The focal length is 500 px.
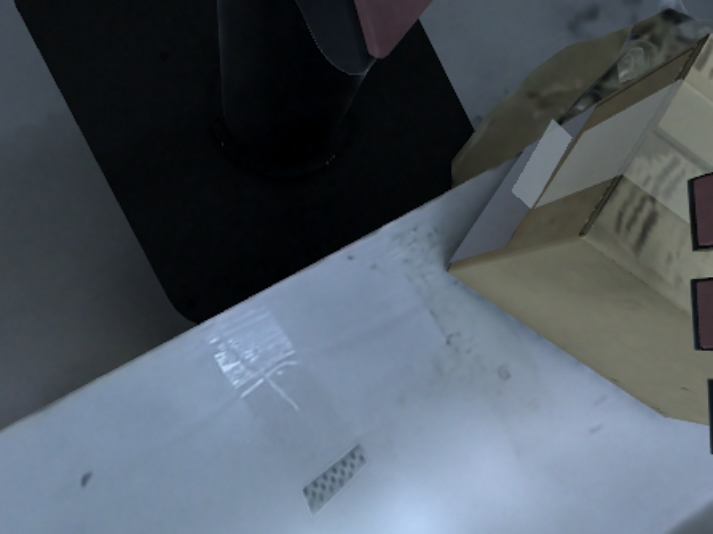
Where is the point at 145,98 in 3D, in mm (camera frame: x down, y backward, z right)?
(-235, -703, -297)

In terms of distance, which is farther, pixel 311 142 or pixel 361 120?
pixel 361 120

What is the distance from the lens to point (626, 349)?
0.291 meters

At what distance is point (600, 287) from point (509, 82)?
119.5 centimetres

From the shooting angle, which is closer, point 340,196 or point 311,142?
point 311,142

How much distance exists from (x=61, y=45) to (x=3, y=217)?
0.485 metres

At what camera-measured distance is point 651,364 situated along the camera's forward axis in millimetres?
290

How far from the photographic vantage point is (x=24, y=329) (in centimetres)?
97.4

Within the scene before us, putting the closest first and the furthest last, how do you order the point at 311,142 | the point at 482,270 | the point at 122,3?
1. the point at 482,270
2. the point at 311,142
3. the point at 122,3

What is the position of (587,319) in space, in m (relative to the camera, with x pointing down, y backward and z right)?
(0.030, -0.281, 0.125)

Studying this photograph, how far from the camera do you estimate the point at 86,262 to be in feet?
3.342

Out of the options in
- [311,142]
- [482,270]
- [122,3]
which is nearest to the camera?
[482,270]

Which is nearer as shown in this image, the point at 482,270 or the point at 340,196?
the point at 482,270

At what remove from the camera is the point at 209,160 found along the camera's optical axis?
2.342 feet

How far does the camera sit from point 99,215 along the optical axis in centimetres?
103.6

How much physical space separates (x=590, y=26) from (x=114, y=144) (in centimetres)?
125.0

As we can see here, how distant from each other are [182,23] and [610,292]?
0.709m

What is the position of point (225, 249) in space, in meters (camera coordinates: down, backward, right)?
(-0.023, -0.704, -0.187)

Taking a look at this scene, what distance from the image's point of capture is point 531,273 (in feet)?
0.875

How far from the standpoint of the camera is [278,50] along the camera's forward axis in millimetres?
441

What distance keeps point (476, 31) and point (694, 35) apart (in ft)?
1.957

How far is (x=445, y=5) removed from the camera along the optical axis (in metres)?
1.291

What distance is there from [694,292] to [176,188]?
0.642 meters
